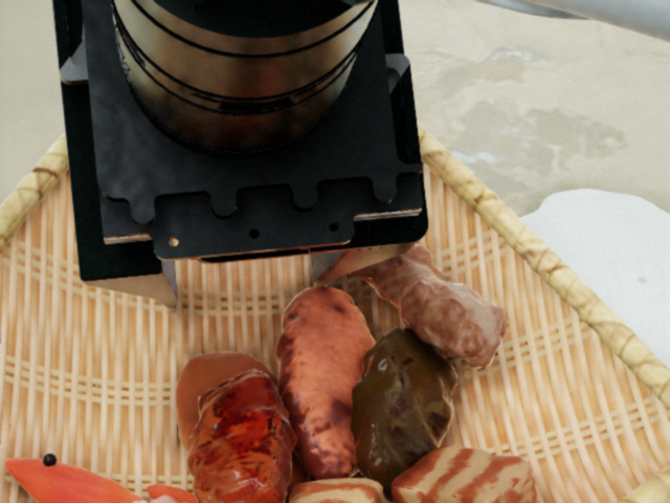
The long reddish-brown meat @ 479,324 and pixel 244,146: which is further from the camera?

the long reddish-brown meat @ 479,324

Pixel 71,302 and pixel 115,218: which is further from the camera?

pixel 71,302

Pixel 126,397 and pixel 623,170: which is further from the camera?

pixel 623,170

